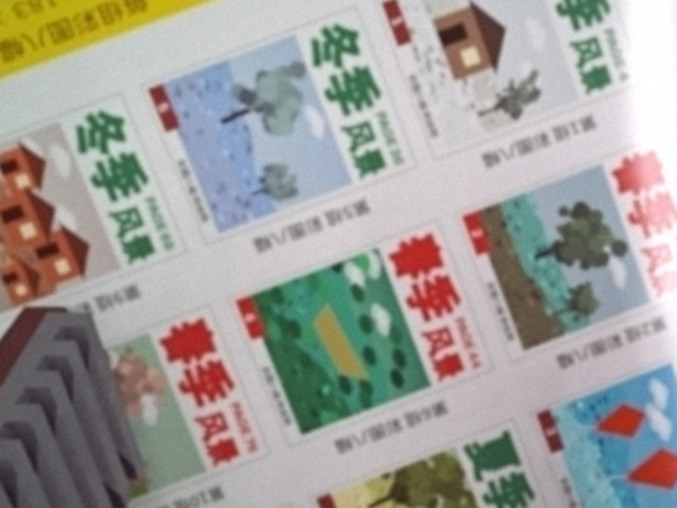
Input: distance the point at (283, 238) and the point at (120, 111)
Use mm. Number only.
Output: 29
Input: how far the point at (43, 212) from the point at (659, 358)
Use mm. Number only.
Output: 93
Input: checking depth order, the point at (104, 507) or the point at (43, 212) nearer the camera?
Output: point at (104, 507)
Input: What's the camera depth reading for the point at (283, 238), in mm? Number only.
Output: 145
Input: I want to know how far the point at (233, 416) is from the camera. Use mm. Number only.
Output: 146
